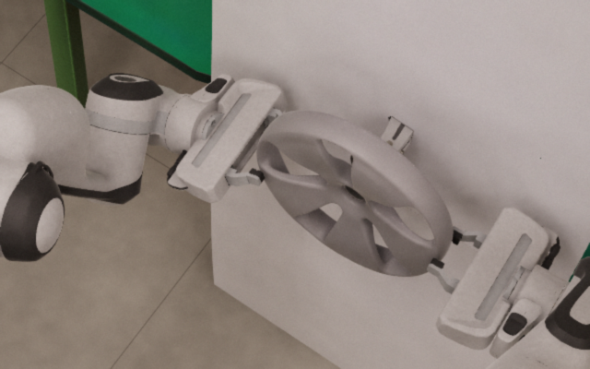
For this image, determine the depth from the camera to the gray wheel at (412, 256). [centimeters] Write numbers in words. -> two hundred eleven centimetres
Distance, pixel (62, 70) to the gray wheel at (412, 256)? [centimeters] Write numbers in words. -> one hundred nineteen centimetres
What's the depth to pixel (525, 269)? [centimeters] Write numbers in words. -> two hundred eight centimetres
